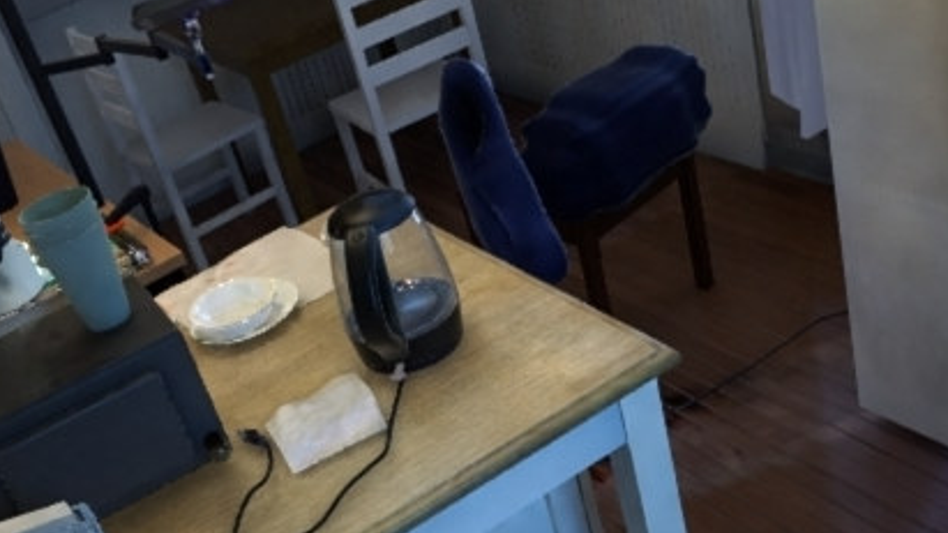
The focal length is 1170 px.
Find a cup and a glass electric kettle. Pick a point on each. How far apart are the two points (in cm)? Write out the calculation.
Cup: pixel (40, 213), depth ~ 138.7 cm
Glass electric kettle: pixel (379, 321), depth ~ 139.3 cm
Offset across the image ~ 42.3 cm
Depth offset = 139.3 - 138.7 = 0.6 cm
Straight-line distance = sqrt(offset across the image**2 + depth offset**2) = sqrt(42.3**2 + 0.6**2) = 42.3 cm
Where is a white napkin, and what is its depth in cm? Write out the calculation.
Pixel: (324, 418)
Edge pixels: (277, 444), (373, 396)
Size in pixels = sqrt((373 - 277)**2 + (444 - 396)**2) = 107 px
Actual size ~ 13.6 cm
Distance from the camera = focal length * actual size / size in pixels = 1170 * 13.6 / 107 = 148.7 cm
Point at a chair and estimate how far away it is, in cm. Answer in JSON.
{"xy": [642, 151], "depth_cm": 266.6}
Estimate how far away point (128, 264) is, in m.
2.148
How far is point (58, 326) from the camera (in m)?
1.457
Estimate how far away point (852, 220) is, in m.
2.173
